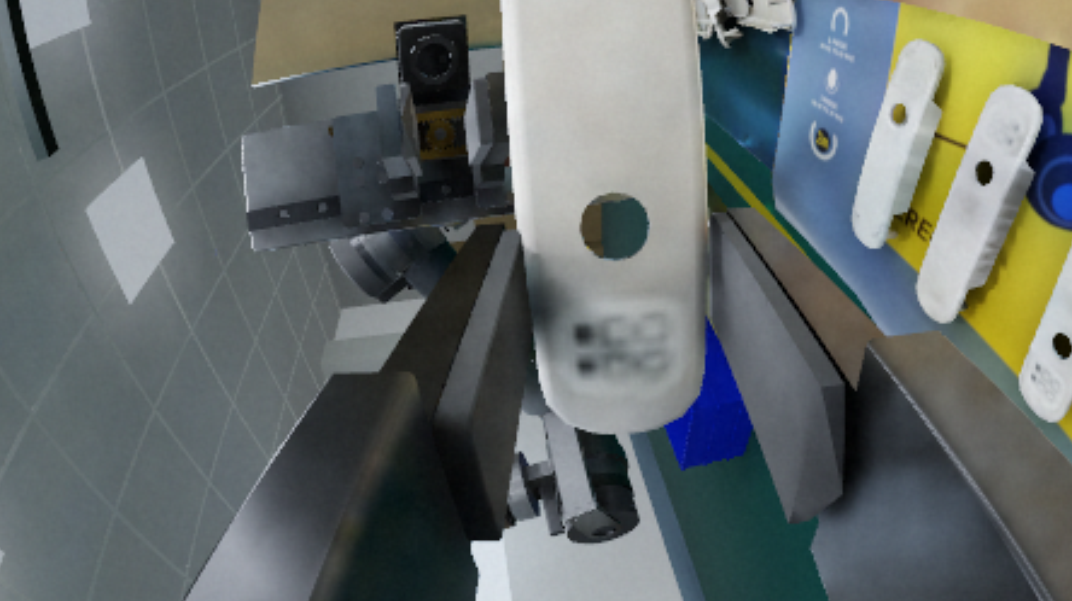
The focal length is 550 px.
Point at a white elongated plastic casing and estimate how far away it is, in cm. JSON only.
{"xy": [573, 20], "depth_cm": 6.3}
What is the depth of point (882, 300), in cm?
23.8
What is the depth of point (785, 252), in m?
0.061
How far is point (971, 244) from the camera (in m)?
0.158
